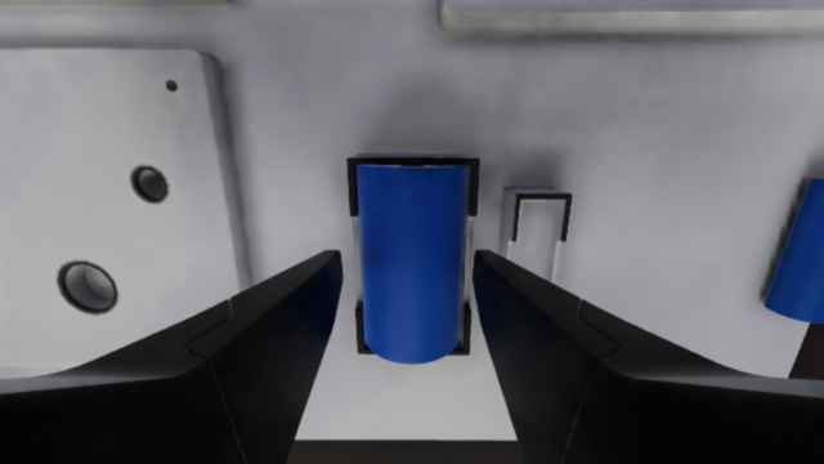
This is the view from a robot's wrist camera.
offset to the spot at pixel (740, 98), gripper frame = Right: 110 mm, up: 46 mm and forward: 31 mm
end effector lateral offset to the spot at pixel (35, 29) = Left: 118 mm
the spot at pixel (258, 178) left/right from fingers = Left: 54 mm
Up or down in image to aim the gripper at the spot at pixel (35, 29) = Up
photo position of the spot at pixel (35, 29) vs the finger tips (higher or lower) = Higher
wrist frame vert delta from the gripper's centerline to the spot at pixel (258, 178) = Up: 20 mm
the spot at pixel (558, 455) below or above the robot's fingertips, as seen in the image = Below
